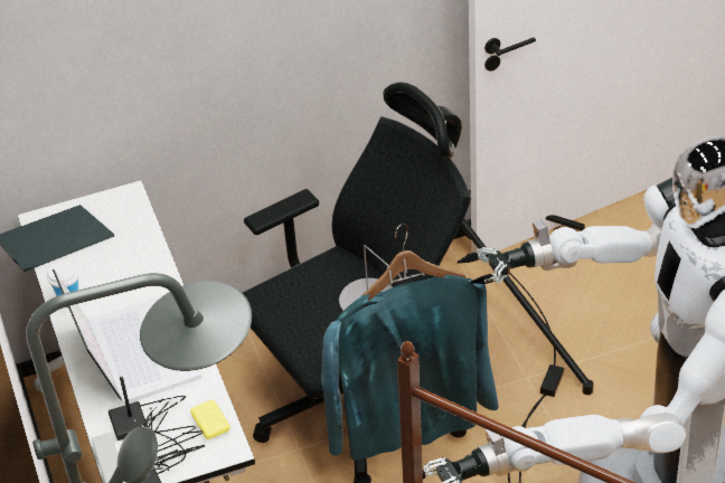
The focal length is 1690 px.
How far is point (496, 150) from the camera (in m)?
5.686
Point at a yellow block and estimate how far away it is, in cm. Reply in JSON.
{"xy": [204, 416], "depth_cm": 457.7}
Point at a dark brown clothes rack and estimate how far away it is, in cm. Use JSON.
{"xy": [406, 398], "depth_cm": 376.7}
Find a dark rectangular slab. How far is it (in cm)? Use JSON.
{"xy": [25, 252], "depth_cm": 511.2}
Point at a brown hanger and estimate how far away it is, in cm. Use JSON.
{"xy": [414, 264], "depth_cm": 448.1}
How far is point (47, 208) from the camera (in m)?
5.260
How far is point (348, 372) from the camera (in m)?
4.652
